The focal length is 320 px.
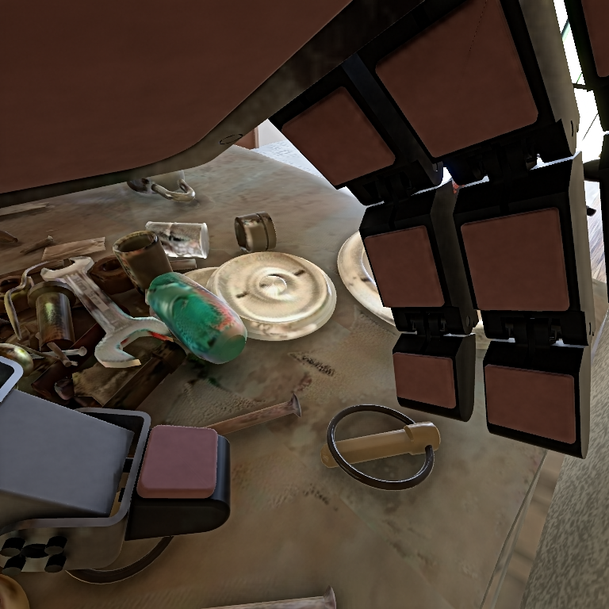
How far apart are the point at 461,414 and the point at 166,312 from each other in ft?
0.502

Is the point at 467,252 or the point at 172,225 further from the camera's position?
the point at 172,225

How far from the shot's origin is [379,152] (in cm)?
9.1

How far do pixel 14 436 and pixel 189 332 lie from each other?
92 millimetres

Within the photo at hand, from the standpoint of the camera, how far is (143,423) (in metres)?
0.106

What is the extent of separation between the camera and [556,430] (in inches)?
3.84

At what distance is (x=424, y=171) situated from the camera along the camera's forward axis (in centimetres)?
10.1

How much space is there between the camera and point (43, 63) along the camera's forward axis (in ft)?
0.072

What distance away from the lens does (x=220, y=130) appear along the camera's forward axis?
2.46 inches

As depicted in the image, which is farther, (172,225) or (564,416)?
(172,225)

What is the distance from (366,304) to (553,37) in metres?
0.168

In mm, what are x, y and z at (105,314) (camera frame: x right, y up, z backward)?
(-119, -6, -194)

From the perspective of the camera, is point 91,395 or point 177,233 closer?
point 91,395

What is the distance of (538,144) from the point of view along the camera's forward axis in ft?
0.266

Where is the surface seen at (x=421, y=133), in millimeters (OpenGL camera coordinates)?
(29, 43, -81)

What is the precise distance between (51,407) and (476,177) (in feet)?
0.460

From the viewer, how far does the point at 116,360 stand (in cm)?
16.1
